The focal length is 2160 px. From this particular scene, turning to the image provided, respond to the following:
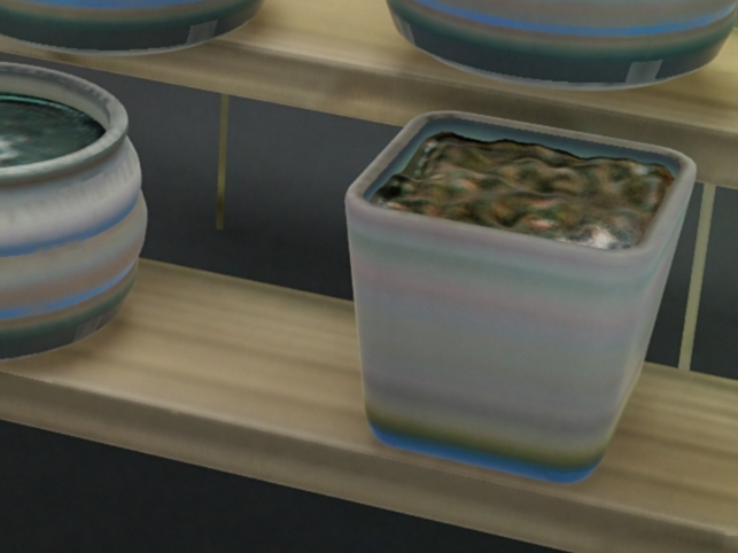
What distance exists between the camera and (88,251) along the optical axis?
368 millimetres

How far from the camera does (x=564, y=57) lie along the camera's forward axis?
35.3 cm

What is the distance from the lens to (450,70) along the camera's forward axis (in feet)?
1.275

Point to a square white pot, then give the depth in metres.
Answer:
(544, 222), 0.342 metres

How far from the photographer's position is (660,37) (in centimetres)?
35.5

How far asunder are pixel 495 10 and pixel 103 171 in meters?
0.073

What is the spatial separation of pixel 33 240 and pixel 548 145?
0.292ft

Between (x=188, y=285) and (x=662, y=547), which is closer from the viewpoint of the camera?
(x=662, y=547)

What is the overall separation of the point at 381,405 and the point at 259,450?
0.077 feet

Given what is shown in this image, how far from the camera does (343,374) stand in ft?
1.244

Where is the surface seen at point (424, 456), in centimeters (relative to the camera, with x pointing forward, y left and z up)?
(35.4, -0.9, -2.9)

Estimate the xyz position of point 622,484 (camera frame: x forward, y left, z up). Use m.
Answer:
(0.350, -0.041, -0.034)

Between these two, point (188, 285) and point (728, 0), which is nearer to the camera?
point (728, 0)

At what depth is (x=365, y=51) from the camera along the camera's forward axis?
39.5cm

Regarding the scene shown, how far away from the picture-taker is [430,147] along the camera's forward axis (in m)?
0.368

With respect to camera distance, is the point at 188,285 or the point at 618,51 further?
the point at 188,285

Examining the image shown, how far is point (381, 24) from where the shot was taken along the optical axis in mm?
408
